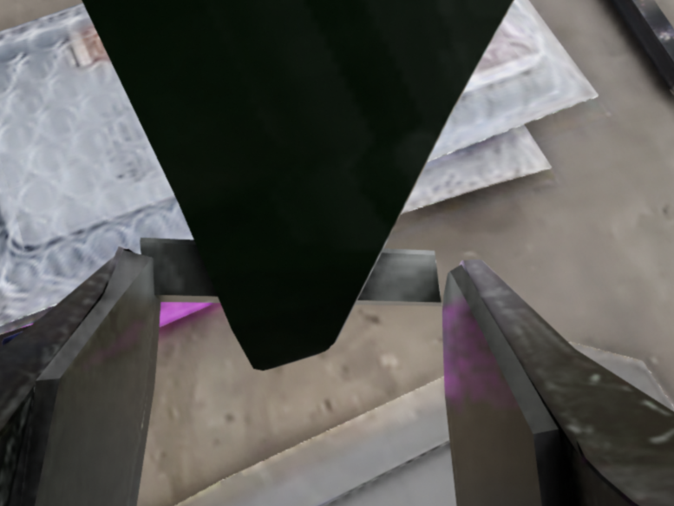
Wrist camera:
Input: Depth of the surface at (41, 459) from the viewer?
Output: 9.0 cm
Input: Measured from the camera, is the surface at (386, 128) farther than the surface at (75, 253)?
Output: no
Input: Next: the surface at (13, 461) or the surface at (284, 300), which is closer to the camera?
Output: the surface at (13, 461)
